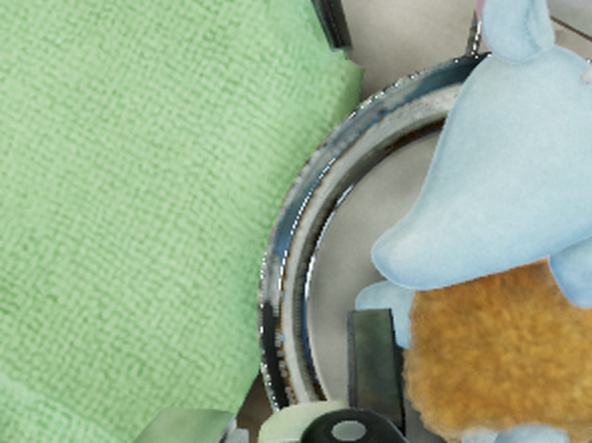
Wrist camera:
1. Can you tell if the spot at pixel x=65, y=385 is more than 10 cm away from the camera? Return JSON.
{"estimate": true}
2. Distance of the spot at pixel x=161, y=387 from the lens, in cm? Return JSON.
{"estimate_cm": 21.6}
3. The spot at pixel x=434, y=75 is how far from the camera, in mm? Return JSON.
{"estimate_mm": 191}
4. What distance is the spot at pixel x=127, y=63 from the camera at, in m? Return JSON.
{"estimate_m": 0.222}
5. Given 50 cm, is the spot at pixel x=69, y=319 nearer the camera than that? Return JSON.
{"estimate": true}
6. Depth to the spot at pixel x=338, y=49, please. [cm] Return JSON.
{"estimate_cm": 21.2}
